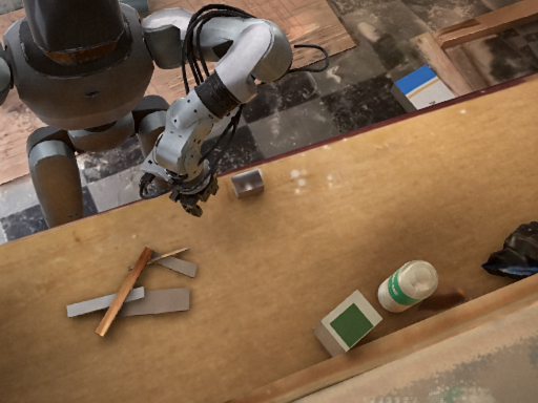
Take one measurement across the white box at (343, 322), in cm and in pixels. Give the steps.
Physical size: about 6.1 cm
Opposite edges: (333, 310), (359, 340)
Apparent size = sqrt((359 - 333)^2 + (340 - 310)^2) = 40 px
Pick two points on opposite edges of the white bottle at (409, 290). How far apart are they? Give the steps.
Physical size: about 6.3 cm
Opposite edges: (397, 269), (417, 303)
Apparent size = sqrt((417 - 397)^2 + (303 - 269)^2) = 39 px
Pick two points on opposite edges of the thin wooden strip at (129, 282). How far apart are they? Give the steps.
Physical size: about 16.4 cm
Opposite edges: (99, 334), (150, 248)
Apparent size = sqrt((150 - 99)^2 + (334 - 248)^2) = 100 px
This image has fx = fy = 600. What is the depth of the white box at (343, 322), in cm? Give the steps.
Depth = focal length * physical size / apparent size = 600 * 6.1 / 40 = 91.5 cm
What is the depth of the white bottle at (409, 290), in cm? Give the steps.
Depth = focal length * physical size / apparent size = 600 * 6.3 / 39 = 96.9 cm
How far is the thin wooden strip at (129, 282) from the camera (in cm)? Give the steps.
Depth = focal length * physical size / apparent size = 600 * 16.4 / 100 = 98.4 cm
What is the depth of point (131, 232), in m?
1.074
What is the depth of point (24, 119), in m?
1.986
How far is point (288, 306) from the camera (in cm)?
105.5
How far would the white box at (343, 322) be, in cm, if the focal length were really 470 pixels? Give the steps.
Depth = focal length * physical size / apparent size = 470 * 6.1 / 40 = 71.7 cm
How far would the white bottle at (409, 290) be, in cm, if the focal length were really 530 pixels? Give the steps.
Depth = focal length * physical size / apparent size = 530 * 6.3 / 39 = 85.6 cm
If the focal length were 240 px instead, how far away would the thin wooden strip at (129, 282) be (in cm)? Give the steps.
Depth = focal length * physical size / apparent size = 240 * 16.4 / 100 = 39.4 cm
